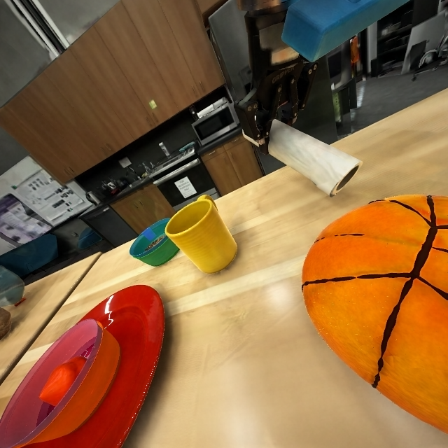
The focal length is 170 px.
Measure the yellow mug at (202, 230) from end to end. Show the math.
Physical size ≈ 12.6 cm
Edges: (182, 209), (232, 261)
Apparent size = √((232 − 182)² + (261 − 209)²) = 72 px
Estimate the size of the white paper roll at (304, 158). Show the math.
Physical size ≈ 13.9 cm
Edges: (269, 141), (349, 180)
Apparent size = √((349 − 269)² + (180 − 141)²) = 89 px
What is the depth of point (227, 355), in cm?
18.9
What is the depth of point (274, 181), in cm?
43.6
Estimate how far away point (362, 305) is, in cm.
9.0
